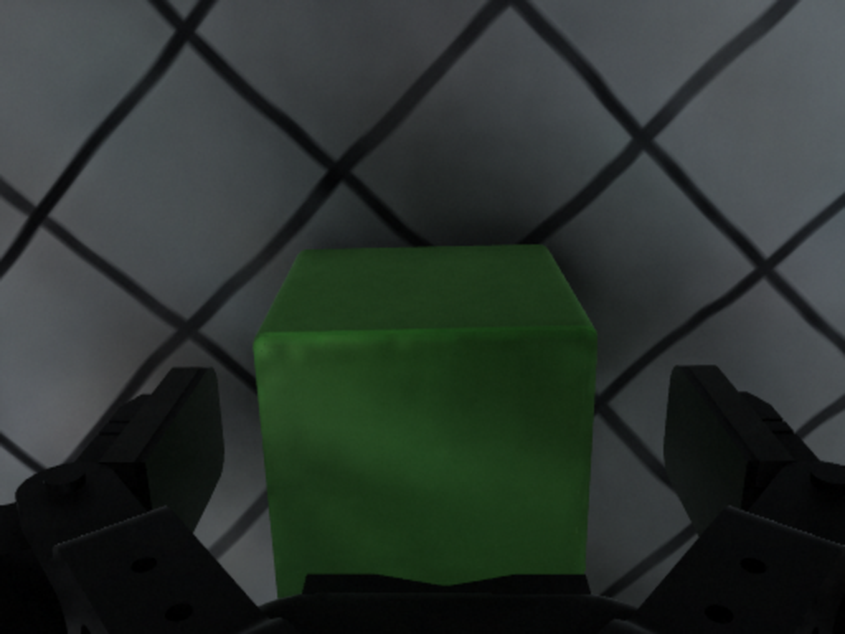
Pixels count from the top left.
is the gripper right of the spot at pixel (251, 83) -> Yes
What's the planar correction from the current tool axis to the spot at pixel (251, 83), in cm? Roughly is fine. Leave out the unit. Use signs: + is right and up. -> [-4, 6]
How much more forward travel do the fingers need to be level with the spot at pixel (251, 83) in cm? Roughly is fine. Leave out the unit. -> 2
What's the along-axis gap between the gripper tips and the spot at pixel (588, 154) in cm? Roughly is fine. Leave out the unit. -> 2
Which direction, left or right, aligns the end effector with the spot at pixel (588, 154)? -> right
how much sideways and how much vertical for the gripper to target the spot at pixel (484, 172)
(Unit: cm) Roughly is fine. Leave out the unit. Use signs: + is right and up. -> [1, 4]
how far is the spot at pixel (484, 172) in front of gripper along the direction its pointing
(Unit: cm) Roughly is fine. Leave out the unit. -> 2
